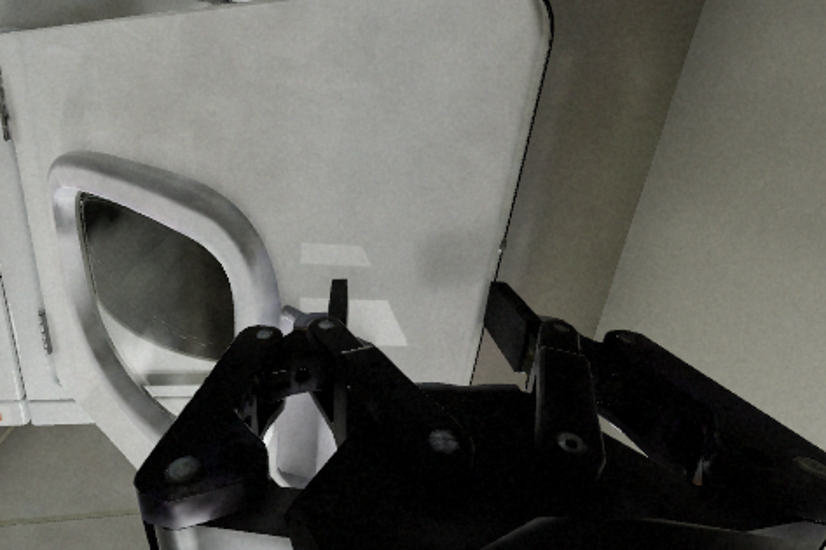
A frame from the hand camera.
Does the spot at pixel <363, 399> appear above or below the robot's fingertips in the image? below
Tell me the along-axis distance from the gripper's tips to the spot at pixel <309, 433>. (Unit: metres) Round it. 0.04
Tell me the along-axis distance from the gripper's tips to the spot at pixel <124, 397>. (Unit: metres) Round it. 0.17
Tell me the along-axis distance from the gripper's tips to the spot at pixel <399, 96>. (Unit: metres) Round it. 0.02
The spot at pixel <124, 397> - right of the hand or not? no
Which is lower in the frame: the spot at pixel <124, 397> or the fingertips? the spot at pixel <124, 397>
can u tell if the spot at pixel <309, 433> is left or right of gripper left
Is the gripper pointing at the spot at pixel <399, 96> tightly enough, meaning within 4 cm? no
